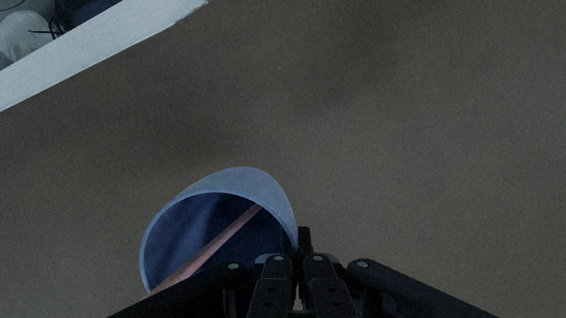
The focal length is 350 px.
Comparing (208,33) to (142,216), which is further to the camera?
(142,216)

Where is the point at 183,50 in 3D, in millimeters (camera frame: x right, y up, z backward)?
(-102, 111, -354)

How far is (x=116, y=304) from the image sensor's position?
17.17 inches

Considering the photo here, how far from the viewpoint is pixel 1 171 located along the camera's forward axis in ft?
1.308

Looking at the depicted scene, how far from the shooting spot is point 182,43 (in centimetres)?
35.2

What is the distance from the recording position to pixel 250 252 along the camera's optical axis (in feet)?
0.807

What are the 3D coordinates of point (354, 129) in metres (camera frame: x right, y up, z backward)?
(0.075, 0.031, -0.364)

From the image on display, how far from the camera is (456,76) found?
0.349 m

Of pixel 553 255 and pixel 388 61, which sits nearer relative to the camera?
pixel 388 61

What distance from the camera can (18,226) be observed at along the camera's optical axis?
1.360 feet

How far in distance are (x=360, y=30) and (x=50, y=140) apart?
357 mm

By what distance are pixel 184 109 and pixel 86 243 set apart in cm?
20.8

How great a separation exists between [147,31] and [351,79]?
8.49 inches

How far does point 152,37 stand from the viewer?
1.169 ft

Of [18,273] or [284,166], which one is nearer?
[284,166]

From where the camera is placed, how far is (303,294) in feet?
0.480

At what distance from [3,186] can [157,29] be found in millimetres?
261
